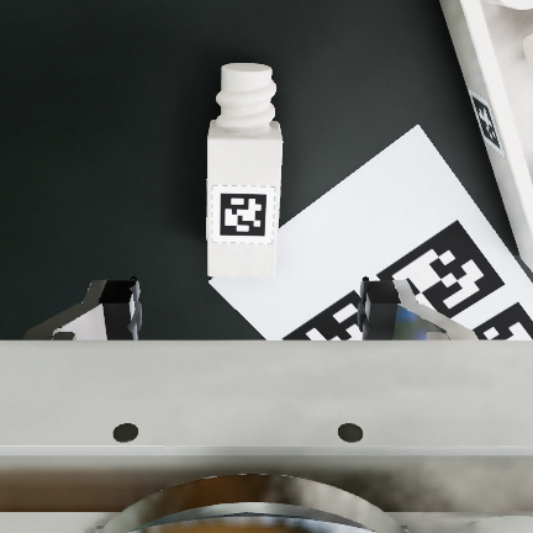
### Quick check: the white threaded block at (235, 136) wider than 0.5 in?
yes

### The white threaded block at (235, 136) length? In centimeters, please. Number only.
9.0

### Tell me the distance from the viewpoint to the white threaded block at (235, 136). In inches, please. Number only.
9.7

